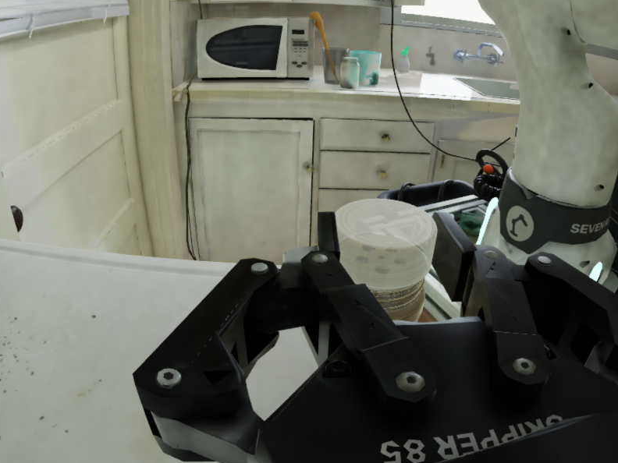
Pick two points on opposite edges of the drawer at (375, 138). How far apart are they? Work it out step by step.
Actual size ~ 12.2 cm
Edges: (375, 151), (376, 120)
Size in pixels = sqrt((376 - 375)**2 + (151 - 120)**2) = 31 px
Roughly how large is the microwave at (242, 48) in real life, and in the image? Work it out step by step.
Actual size ~ 46.8 cm
Edges: (196, 48), (313, 48)
Size in pixels = 313 - 196 = 117 px
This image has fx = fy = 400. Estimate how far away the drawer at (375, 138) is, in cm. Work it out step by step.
Distance from the camera = focal length * actual size / size in pixels = 400 * 12.2 / 31 = 157.4 cm
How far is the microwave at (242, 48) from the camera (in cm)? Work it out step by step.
Distance from the camera = focal length * actual size / size in pixels = 400 * 46.8 / 117 = 160.0 cm
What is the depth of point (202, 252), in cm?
173.3
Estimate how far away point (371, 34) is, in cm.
195.6
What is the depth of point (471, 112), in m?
1.480
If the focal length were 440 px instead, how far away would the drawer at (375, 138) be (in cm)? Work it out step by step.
Distance from the camera = focal length * actual size / size in pixels = 440 * 12.2 / 31 = 173.2 cm
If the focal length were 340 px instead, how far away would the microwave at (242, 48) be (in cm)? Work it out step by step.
Distance from the camera = focal length * actual size / size in pixels = 340 * 46.8 / 117 = 136.0 cm
